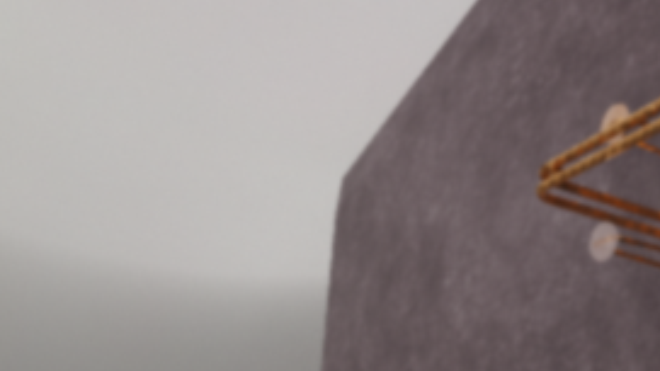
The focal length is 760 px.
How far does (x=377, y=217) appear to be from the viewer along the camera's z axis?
1.136 m

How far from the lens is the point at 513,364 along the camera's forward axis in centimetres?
67.5

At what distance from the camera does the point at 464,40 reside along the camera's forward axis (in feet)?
3.298

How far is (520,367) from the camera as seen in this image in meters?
0.663

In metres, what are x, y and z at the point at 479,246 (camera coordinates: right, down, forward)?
(0.163, 0.066, 0.801)

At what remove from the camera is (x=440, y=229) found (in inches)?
35.75

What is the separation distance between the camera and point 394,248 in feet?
3.396

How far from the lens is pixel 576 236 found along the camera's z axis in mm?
634

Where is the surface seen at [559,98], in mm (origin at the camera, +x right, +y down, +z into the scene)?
(228, -86, 724)

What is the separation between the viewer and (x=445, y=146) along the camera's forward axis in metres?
0.963

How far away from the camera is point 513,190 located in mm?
762
